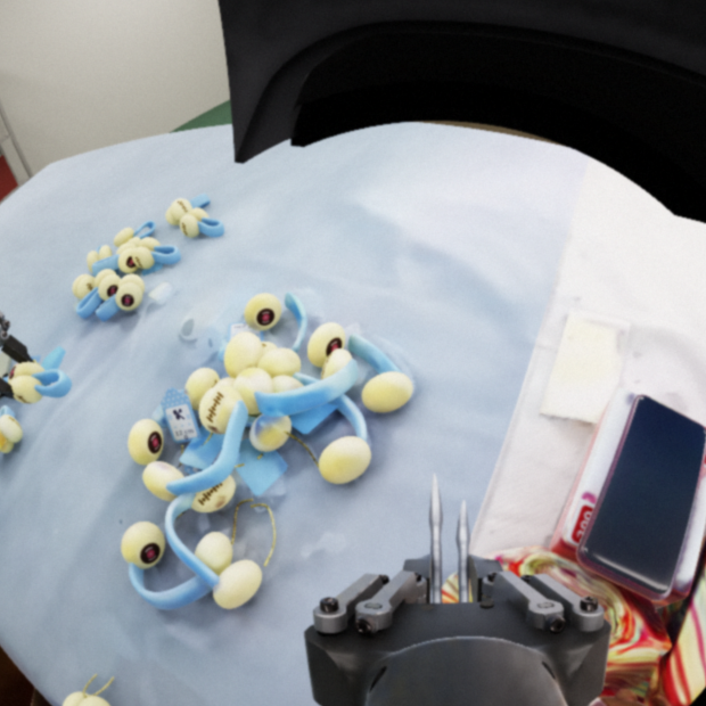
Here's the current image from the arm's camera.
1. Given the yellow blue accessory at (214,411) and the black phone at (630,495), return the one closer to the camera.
the black phone
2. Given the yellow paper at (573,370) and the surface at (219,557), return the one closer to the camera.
the surface at (219,557)
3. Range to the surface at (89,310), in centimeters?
62.0 centimeters
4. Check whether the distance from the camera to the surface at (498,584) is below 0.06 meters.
no
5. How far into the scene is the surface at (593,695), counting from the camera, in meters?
0.080 meters
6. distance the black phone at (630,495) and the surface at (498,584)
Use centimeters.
17.7 centimeters
